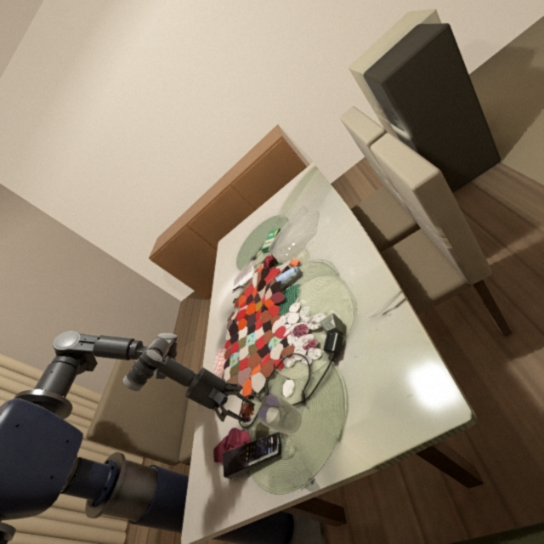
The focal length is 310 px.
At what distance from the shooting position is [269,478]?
86.7 cm

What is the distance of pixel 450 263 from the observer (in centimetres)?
119.7

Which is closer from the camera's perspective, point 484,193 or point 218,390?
point 218,390

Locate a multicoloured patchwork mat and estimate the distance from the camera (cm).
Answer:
(253, 288), 150.1 cm

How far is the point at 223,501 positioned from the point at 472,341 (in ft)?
4.058

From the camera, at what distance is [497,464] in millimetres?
1128

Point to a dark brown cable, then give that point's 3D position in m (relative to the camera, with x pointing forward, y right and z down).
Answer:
(302, 396), at (0.941, 0.092, 0.378)

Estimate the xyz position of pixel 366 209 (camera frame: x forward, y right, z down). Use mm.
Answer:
(1765, 540, -356)

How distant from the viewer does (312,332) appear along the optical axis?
1.086m

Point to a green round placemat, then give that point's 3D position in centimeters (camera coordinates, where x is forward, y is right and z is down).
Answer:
(318,416), at (87.8, 13.1, 41.1)

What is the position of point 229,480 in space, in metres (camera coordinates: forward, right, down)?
(0.959, -0.133, 0.647)

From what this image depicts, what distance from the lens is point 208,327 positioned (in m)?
1.626

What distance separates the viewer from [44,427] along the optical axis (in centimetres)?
92.9

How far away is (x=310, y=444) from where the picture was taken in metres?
0.844

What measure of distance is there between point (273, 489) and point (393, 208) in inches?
53.38

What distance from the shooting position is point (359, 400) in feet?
2.704

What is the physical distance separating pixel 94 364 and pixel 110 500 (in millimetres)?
492

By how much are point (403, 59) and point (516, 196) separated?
0.961 metres

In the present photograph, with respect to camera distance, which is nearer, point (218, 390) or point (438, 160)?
point (218, 390)

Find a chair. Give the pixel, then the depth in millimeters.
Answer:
[436,253], 1269 millimeters

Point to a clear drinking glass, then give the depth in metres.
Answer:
(285, 412), 0.855 metres

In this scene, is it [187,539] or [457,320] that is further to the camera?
[457,320]
